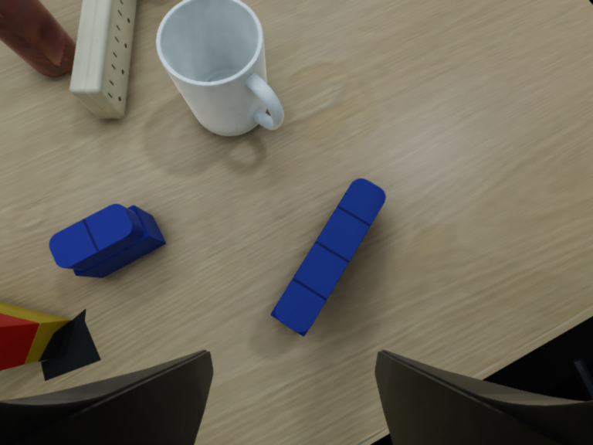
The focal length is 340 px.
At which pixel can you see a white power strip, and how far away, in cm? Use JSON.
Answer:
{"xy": [113, 47], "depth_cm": 31.7}

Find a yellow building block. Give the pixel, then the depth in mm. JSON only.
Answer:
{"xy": [53, 324], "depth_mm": 276}

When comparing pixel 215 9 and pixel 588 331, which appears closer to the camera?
pixel 215 9

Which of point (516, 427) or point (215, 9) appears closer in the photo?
point (516, 427)

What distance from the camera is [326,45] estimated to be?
355mm

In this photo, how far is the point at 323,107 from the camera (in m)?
0.341

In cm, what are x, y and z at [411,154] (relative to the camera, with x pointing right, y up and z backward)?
(11.0, 6.5, -33.0)

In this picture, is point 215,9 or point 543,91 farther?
point 543,91

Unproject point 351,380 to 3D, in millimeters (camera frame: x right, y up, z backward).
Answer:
(46, -132, -288)

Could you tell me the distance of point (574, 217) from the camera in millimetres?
317

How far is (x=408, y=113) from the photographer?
0.339 m

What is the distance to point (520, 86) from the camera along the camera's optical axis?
1.135 feet

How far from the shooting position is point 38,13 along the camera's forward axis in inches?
11.52

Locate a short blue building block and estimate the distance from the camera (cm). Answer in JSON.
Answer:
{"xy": [108, 239], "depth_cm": 25.4}

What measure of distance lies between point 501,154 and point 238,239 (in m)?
0.263

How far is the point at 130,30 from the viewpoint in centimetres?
35.0

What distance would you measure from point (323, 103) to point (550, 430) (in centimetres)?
33.1

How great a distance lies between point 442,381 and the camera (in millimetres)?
72

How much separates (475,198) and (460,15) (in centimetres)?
20.1

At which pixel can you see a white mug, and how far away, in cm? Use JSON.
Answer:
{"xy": [197, 62], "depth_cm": 31.3}

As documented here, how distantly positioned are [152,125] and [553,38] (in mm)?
419
